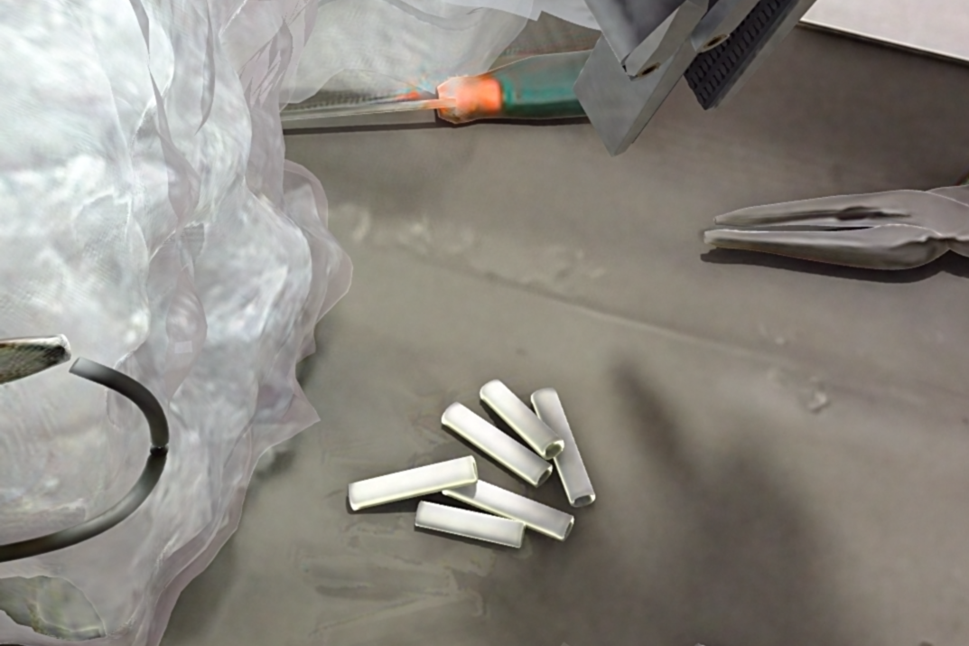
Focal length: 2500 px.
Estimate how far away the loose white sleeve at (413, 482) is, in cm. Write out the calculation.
True span ≈ 3.7 cm
Edge pixels: (348, 497), (476, 468)
Span in the image = sqrt((476 - 348)^2 + (497 - 468)^2) = 131 px
Distance = focal length * true span / span in the image = 2500 * 3.7 / 131 = 70.6 cm
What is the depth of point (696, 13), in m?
0.55
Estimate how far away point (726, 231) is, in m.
0.77
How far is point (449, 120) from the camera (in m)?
0.81
